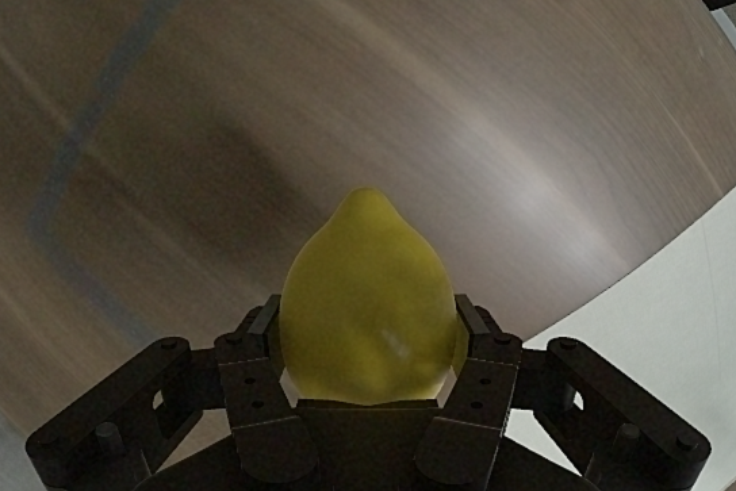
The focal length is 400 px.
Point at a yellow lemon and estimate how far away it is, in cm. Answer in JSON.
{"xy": [384, 315], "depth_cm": 10.9}
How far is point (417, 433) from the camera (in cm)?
7.0
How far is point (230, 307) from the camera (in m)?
0.25
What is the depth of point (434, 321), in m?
0.12
